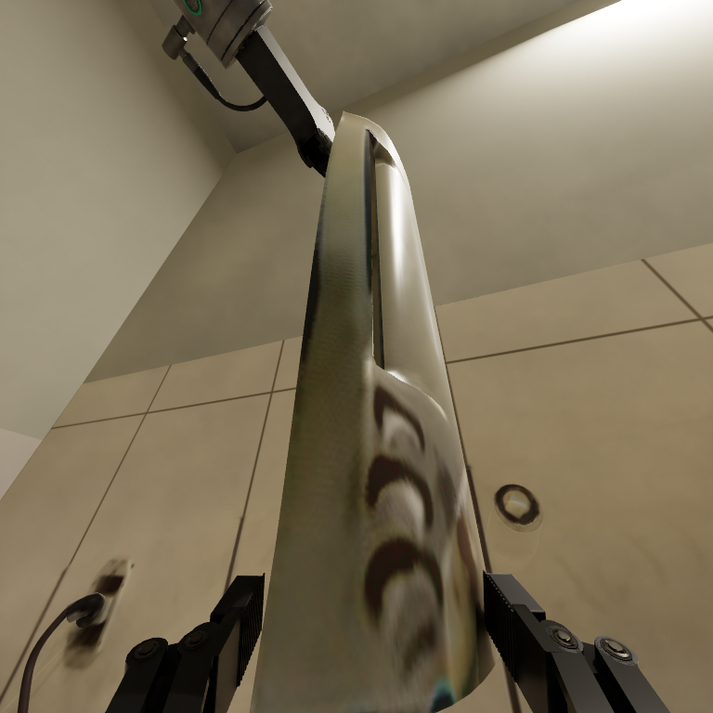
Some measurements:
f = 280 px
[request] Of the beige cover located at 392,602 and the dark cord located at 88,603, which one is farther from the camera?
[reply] dark cord
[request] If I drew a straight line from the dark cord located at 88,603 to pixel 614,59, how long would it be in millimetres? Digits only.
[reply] 1699
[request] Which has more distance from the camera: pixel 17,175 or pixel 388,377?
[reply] pixel 17,175
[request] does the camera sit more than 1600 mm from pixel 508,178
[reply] no
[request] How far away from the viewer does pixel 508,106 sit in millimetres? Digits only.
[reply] 890
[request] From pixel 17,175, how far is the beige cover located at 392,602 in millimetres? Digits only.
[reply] 1223
